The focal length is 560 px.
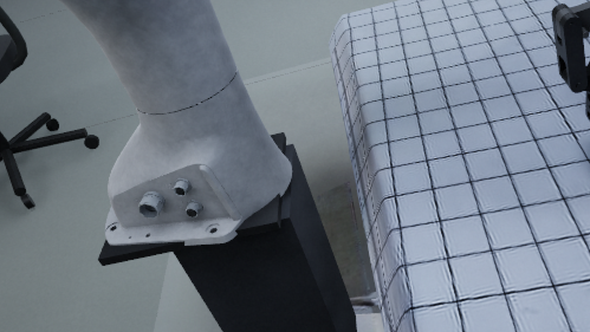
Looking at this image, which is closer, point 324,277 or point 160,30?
point 160,30

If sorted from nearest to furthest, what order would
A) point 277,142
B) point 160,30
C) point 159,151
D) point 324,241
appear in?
point 160,30 → point 159,151 → point 277,142 → point 324,241

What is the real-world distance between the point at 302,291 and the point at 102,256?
0.23 m

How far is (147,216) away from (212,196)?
0.07 metres

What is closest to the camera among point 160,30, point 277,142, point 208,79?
point 160,30

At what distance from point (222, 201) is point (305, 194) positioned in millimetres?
160

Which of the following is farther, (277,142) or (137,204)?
(277,142)

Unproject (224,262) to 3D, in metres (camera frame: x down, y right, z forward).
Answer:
(0.111, -0.081, 0.646)

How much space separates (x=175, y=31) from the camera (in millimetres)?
504

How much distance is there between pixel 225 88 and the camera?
1.829 ft

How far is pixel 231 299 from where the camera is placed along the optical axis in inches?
26.94

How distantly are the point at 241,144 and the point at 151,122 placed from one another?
90mm

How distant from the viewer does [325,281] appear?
0.72 metres

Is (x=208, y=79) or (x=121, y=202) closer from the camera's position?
(x=208, y=79)

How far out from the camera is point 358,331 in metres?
1.28

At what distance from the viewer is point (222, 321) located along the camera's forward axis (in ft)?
2.33

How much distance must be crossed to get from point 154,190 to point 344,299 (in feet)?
1.22

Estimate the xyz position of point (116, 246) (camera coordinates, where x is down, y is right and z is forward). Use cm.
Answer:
(8.9, -19.5, 63.4)

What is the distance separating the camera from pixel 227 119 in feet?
1.86

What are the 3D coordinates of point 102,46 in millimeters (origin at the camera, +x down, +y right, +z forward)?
(-106, -172, 524)

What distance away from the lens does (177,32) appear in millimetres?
506

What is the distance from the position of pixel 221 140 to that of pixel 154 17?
0.448 ft

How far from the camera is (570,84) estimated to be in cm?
38.2
